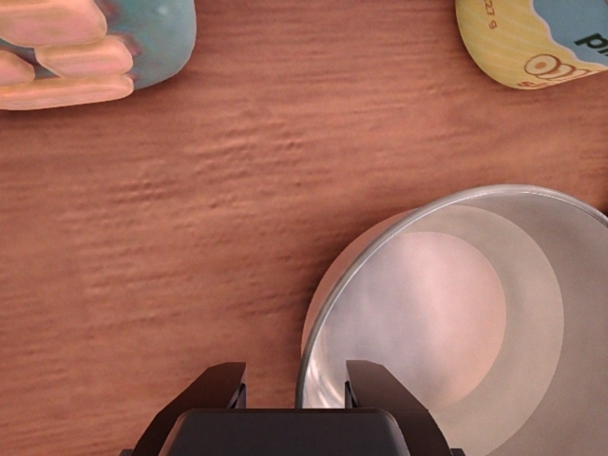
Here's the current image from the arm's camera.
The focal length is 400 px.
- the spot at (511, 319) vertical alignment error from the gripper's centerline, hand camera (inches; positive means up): +0.1
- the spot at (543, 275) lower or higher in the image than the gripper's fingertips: higher
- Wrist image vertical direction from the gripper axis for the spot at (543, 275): up
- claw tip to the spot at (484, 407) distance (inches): 3.9
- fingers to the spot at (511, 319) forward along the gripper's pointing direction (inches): 2.1
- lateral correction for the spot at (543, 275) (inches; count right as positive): +3.8
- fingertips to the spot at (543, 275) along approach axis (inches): 1.7
